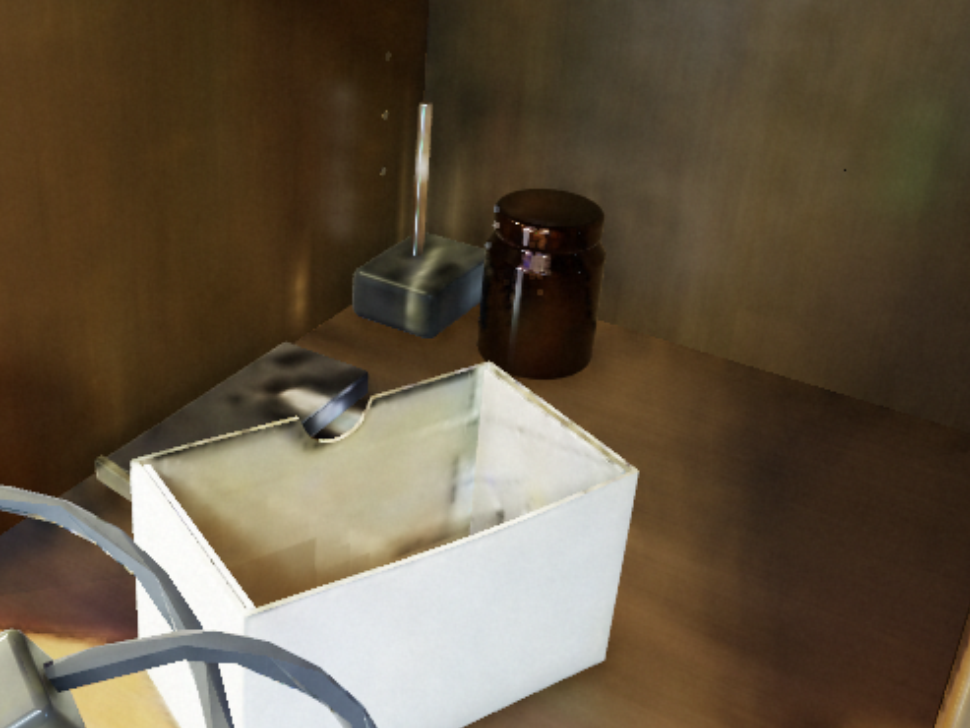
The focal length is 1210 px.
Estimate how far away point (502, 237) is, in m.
0.587
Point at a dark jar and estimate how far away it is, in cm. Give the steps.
Position in the image: (557, 309)
Edge pixels: (534, 379), (550, 189)
Size in pixels = √((550 − 534)² + (379 − 189)²) = 191 px
True size ≈ 9.5 cm
Depth = focal length × true size / size in pixels = 1210 × 9.5 / 191 = 60.2 cm
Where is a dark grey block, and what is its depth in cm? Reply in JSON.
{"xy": [414, 303], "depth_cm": 63.0}
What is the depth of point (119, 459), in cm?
50.6
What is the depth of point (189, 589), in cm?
35.6
